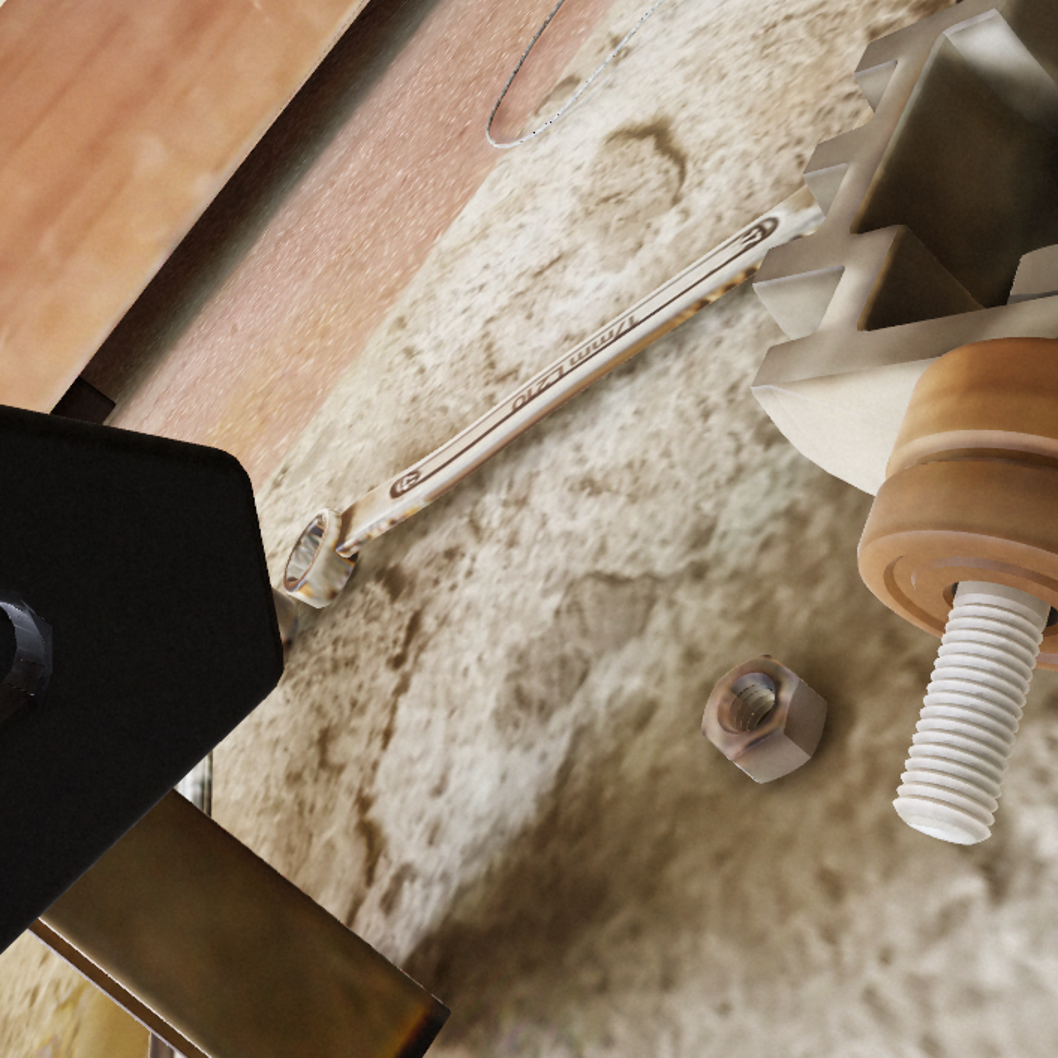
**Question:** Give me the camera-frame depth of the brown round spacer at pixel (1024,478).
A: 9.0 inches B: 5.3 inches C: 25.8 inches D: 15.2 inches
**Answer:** B

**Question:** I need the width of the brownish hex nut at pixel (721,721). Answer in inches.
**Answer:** 0.8 inches

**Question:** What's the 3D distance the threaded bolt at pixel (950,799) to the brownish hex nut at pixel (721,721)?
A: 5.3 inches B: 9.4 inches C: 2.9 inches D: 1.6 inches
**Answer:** C

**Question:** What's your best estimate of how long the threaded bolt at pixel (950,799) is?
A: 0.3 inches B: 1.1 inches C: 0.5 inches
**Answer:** B

